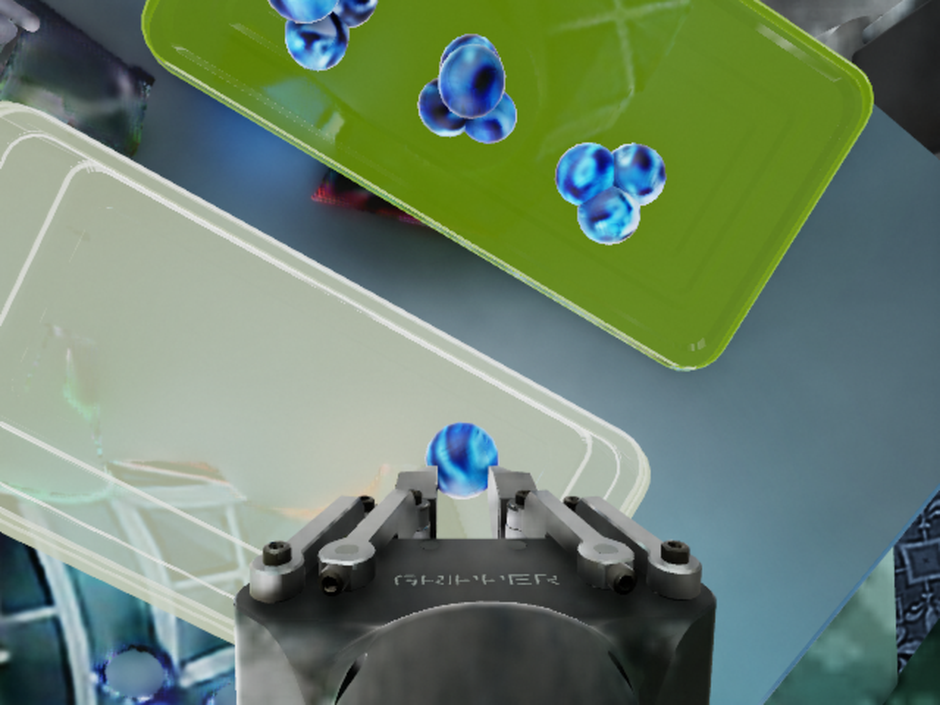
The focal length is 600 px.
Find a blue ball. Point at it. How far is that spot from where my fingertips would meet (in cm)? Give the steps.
Where the fingertips would meet: at (461, 467), depth ~ 23.2 cm
Blue ball: at (467, 445), depth ~ 21.6 cm
Forward = object depth - fingertip depth = 21.6 - 23.2 = -1.6 cm
Right of the fingertips ~ 0.2 cm
Down from the fingertips ~ -1.1 cm
Total distance = sqrt(forward**2 + right**2 + down**2) = sqrt((-1.6)**2 + 0.2**2 + (-1.1)**2) = 2.0 cm
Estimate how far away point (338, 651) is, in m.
0.098
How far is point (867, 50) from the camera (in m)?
0.685
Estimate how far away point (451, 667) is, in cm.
7.5
